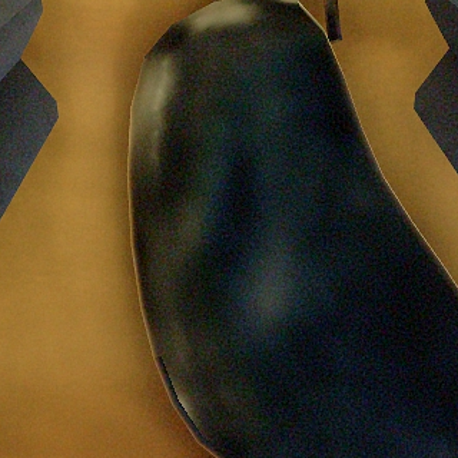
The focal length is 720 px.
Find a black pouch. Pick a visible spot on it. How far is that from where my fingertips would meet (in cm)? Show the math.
Where the fingertips would meet: pixel (234, 43), depth ≈ 11.4 cm
Black pouch: pixel (275, 262), depth ≈ 11.0 cm
Forward = object depth - fingertip depth = 11.0 - 11.4 = -0.4 cm
Right of the fingertips ≈ 0.6 cm
Down from the fingertips ≈ 3.5 cm
Straight-line distance = sqrt(forward^2 + right^2 + down^2) = sqrt((-0.4)^2 + 0.6^2 + 3.5^2) = 3.6 cm
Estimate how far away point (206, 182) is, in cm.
11.1
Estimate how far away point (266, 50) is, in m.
0.111
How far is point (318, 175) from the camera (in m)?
0.110
